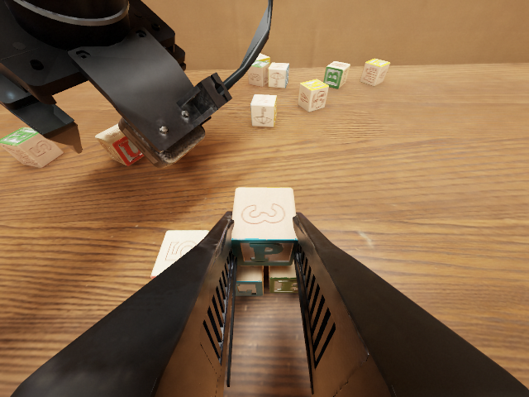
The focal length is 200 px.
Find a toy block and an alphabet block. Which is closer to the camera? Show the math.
Toy block: pixel (267, 113), depth ~ 25.4 cm
Alphabet block: pixel (265, 210), depth ~ 9.2 cm
Comparison: 9.2 < 25.4
Answer: alphabet block
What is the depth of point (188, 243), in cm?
12.7
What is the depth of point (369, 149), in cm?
23.5
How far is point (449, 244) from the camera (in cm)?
15.7
